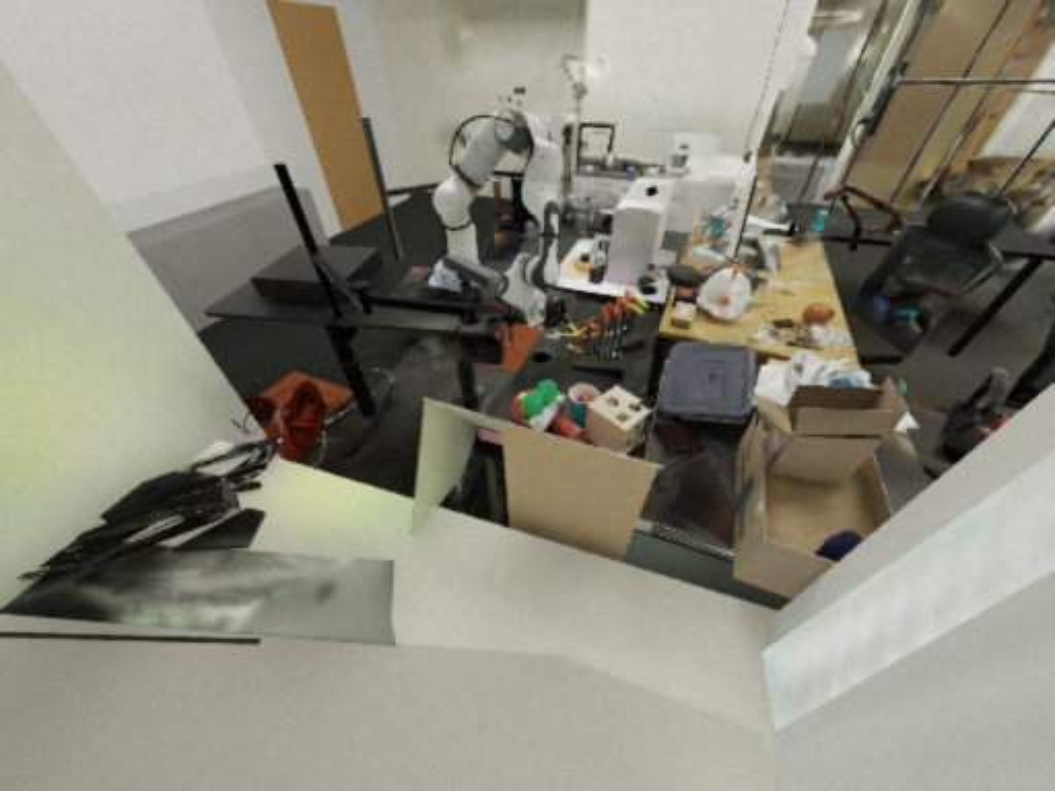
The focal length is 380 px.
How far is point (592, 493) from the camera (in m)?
0.838
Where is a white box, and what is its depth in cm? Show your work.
Location: (643, 200)
Edges: (612, 224), (663, 235)
Apparent size = sqrt((663 - 612)^2 + (235 - 224)^2) = 52 px
Physical size ≈ 30.0 cm
Distance = focal length * physical size / apparent size = 380 * 30.0 / 52 = 219.2 cm
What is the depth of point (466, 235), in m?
1.421
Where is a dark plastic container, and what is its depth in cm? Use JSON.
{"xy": [699, 386], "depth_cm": 122.4}
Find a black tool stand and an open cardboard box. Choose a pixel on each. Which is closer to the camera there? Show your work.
Black tool stand: at (610, 369), depth ≈ 144.5 cm
Open cardboard box: at (839, 415), depth ≈ 73.0 cm
Depths: 73.0 < 144.5
Answer: open cardboard box
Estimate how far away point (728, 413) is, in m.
1.086
